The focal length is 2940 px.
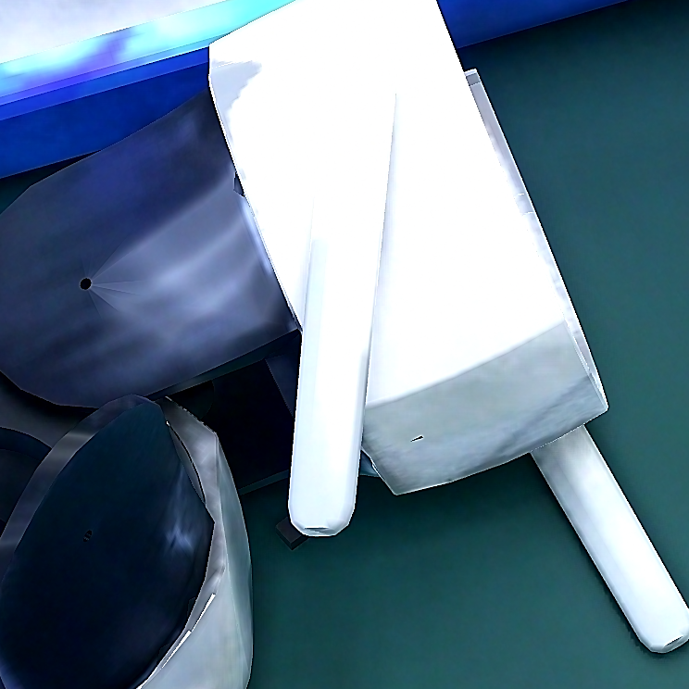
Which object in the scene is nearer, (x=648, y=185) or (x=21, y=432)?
(x=21, y=432)

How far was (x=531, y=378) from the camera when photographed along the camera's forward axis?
72.5 cm

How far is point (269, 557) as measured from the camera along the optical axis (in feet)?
2.583

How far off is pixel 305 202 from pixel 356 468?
77mm

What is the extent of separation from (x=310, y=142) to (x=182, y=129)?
0.134 ft

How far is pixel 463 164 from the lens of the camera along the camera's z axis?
2.300ft

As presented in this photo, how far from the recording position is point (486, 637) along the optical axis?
77.0 centimetres

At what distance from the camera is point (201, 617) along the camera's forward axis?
2.337 feet

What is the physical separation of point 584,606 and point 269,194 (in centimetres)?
14.7

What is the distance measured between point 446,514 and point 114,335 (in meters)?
0.117

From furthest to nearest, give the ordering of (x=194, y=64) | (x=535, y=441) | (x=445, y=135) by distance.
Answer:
(x=194, y=64)
(x=535, y=441)
(x=445, y=135)

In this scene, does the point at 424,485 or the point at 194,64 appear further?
the point at 194,64

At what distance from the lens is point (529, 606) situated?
774 millimetres

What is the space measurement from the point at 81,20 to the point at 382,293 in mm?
188

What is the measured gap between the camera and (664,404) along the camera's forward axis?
804 mm

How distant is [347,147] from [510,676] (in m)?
0.155

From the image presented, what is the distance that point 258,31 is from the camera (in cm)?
75.8

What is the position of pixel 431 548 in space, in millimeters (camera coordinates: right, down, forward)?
(23, 55, 785)

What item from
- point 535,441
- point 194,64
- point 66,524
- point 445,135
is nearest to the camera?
point 66,524

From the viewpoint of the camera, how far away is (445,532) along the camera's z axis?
788 mm

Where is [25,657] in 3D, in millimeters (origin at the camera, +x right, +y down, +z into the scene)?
(-73, 72, 675)

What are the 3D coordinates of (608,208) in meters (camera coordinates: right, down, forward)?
(0.076, -0.039, 0.840)

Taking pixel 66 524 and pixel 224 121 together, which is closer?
pixel 66 524
